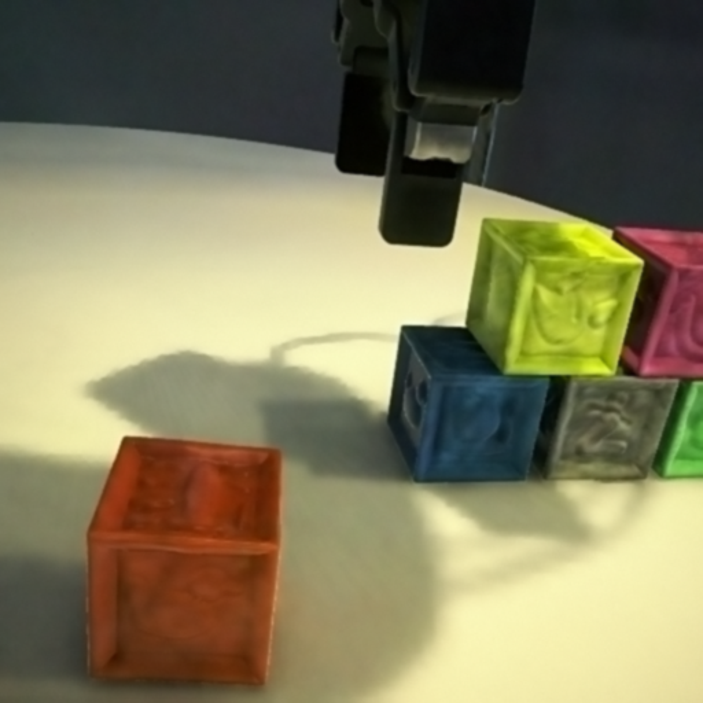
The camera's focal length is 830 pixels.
The vector from the surface at (192, 574) to the red-orange building block at (194, 577) has a length of 1 mm.
The vector from the lime green building block at (527, 283) to the surface at (243, 127) has a length of 917 mm.
The vector from the surface at (585, 655) to the blue building block at (474, 434) has a length of 109 mm.
The vector from the surface at (628, 59) to the surface at (205, 515) has a length of 1191 mm.
The vector from the surface at (88, 111) to the surface at (593, 41) has a length of 728 mm.
The lime green building block at (527, 283) is at a depth of 338 mm.
Relative to the camera, the blue building block at (474, 434) sits at a depth of 365 mm.
The z-distance from the camera to the red-orange building block at (194, 577) is 240 mm.
